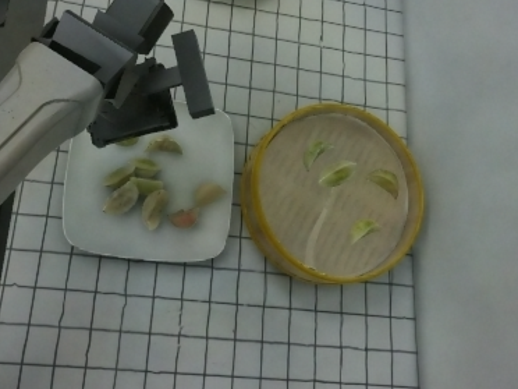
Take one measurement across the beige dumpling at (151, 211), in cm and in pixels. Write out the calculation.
True size ≈ 5.6 cm
Edges: (146, 226), (161, 189)
Size in pixels = √((161 - 146)² + (226 - 189)²) = 40 px
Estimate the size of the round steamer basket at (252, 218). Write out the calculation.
True size ≈ 26.9 cm
Edges: (240, 194), (423, 194)
Size in pixels = 423 - 240 = 183 px
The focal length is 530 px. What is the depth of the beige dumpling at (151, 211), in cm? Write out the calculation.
Distance from the camera = focal length × true size / size in pixels = 530 × 5.6 / 40 = 74.2 cm
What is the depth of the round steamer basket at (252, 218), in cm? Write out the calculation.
Distance from the camera = focal length × true size / size in pixels = 530 × 26.9 / 183 = 77.9 cm
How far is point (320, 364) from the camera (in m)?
0.75
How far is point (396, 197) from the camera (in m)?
0.80
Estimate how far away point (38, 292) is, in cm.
70.0
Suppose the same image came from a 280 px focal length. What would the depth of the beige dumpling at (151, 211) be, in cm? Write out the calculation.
Distance from the camera = focal length × true size / size in pixels = 280 × 5.6 / 40 = 39.2 cm
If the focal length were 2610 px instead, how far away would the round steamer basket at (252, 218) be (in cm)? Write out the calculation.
Distance from the camera = focal length × true size / size in pixels = 2610 × 26.9 / 183 = 383.7 cm
